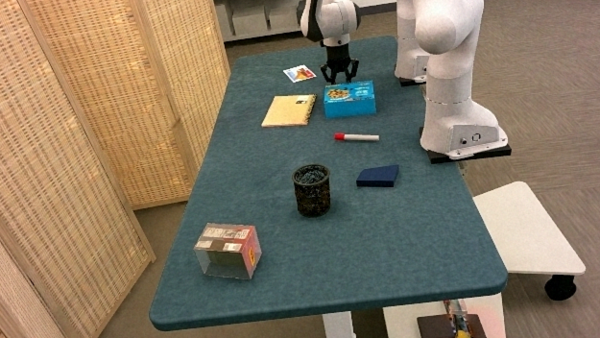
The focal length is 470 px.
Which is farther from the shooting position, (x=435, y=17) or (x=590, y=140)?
(x=590, y=140)

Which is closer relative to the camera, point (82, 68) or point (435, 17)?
point (435, 17)

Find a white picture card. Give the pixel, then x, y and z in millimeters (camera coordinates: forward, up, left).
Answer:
[298, 72], at (1891, 388, 7)

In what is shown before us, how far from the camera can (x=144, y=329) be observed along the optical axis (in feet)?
6.11

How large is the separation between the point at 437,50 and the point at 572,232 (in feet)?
4.43

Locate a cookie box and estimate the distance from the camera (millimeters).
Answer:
(343, 93), 1538 millimeters

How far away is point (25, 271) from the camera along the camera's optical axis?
151.6 centimetres

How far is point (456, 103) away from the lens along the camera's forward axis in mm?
1156

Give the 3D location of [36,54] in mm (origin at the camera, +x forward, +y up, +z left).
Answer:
(1542, 372, 856)

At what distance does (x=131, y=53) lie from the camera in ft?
6.93

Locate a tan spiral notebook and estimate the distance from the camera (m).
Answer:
(300, 114), 1.559 m

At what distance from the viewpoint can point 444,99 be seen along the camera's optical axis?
1155mm

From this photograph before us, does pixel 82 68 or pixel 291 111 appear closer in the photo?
pixel 291 111

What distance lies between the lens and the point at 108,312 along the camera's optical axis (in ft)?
6.22

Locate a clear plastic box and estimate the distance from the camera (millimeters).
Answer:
(233, 259), 950 millimeters

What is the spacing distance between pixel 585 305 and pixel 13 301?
70.74 inches

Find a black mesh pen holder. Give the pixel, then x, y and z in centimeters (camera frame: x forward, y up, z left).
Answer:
[307,210], at (110.6, -9.9, -1.8)

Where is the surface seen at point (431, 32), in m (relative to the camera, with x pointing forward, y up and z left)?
(1.007, 0.294, -0.283)

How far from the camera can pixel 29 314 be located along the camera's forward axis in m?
1.26

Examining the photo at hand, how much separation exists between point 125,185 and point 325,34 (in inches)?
59.89

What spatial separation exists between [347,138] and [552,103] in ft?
6.79

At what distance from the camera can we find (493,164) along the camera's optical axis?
7.960 ft
